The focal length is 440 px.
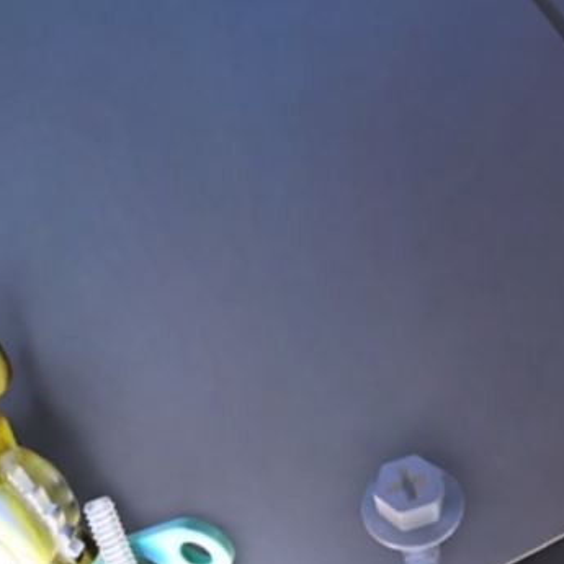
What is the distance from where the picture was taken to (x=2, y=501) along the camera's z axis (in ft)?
0.451

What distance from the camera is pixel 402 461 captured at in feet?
0.399

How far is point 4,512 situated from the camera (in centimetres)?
13.4

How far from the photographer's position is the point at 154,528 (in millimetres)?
169
